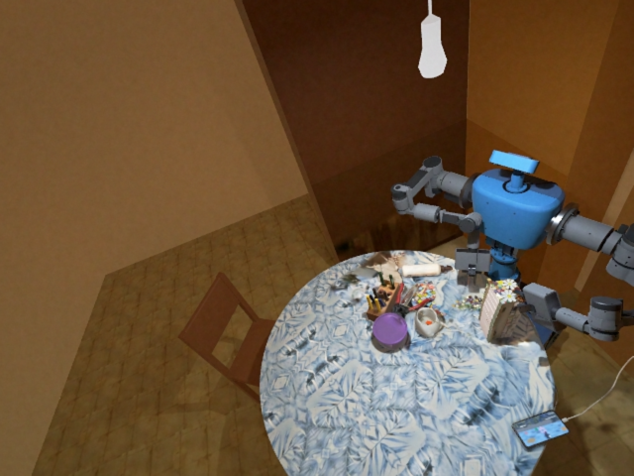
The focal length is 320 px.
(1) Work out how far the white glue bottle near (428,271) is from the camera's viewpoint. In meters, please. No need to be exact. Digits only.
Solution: 1.6
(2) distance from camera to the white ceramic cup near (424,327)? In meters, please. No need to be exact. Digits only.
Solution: 1.3
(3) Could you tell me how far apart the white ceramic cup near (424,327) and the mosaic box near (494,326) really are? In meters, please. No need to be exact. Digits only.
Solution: 0.3
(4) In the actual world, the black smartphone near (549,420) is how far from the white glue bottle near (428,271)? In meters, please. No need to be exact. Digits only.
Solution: 0.7
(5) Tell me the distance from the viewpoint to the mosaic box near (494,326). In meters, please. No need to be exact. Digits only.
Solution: 1.2
